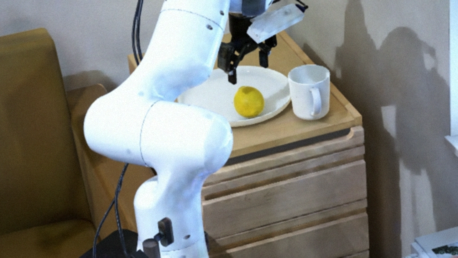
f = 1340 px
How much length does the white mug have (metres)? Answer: about 0.13 metres
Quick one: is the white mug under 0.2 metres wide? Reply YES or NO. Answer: YES
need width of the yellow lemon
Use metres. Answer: about 0.07 metres
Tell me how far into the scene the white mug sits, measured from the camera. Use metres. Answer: about 2.89 metres
